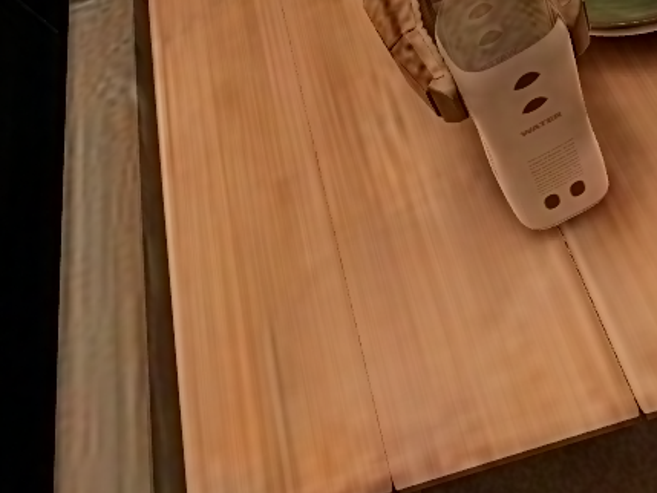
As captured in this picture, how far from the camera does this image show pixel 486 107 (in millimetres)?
368

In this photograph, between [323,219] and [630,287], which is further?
[323,219]

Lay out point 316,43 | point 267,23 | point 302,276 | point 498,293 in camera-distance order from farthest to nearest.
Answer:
1. point 267,23
2. point 316,43
3. point 302,276
4. point 498,293

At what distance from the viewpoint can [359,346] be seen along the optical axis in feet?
1.666

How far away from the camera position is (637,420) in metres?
0.418

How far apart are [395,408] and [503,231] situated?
139mm

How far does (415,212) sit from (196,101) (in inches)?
10.81

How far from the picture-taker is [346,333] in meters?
0.517

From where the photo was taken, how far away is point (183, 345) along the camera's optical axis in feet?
1.884

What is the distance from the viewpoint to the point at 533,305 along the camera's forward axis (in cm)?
46.9

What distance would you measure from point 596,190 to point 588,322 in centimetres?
8.0

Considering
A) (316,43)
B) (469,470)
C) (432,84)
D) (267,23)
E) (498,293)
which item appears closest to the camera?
(432,84)

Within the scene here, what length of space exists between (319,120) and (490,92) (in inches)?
11.10

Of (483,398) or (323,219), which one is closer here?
(483,398)

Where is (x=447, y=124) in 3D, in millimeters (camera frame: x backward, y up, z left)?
(-565, 92, -91)

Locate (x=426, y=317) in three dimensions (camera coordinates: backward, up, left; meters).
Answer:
(-0.496, -0.048, -0.066)

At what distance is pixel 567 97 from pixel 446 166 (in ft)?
0.571

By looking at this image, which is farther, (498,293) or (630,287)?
(498,293)

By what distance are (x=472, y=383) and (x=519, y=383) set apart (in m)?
0.029

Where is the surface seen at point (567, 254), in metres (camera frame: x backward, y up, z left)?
(-0.475, -0.006, -0.153)

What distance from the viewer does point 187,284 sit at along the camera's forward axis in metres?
0.602

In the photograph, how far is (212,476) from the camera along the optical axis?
20.03 inches

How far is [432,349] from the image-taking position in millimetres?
484
